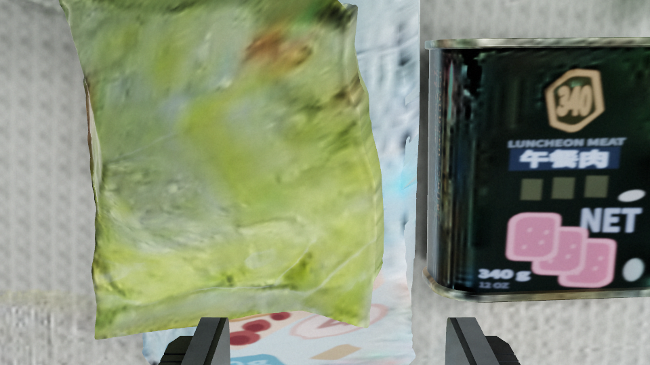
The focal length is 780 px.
I want to know how far the black luncheon meat tin at (531, 147) is from the camera. Roughly is fine. Don't use digits. Twenty-seven centimetres.
How much further from the lens than the yellow green snack bag at (209, 127) is point (505, 296)? Roughly is fine. Don't use digits. Five centimetres.
Camera-wise, point (212, 147) or point (476, 357), which is closer? Point (476, 357).
what depth is point (159, 91) at
Roughly is fine. Don't use digits. Twenty-two centimetres.
Which lies at the greater depth: point (571, 255) or point (114, 250)? Point (571, 255).
